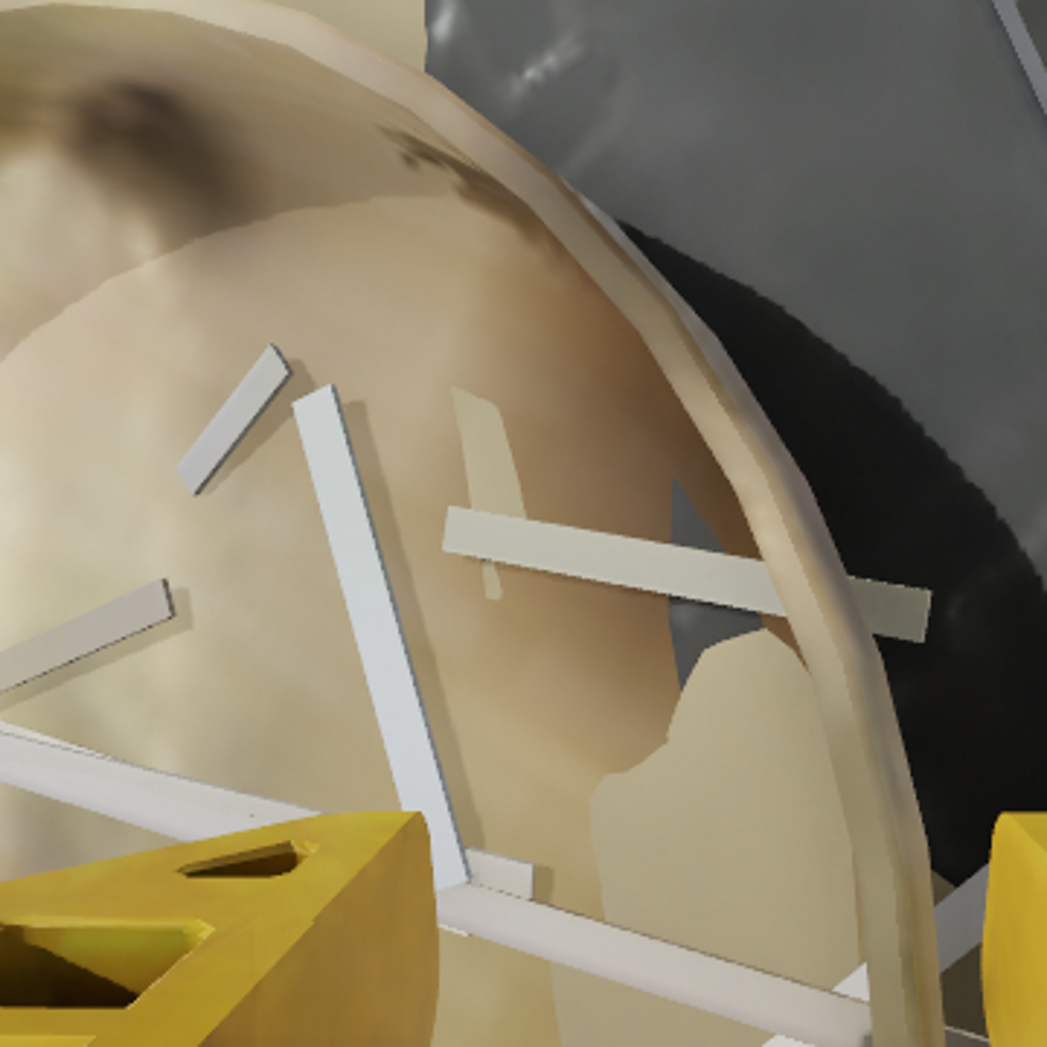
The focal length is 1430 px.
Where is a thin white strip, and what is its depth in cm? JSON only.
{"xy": [321, 420], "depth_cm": 13.4}
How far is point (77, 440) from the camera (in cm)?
15.1
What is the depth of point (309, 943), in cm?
6.2
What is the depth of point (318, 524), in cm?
13.7
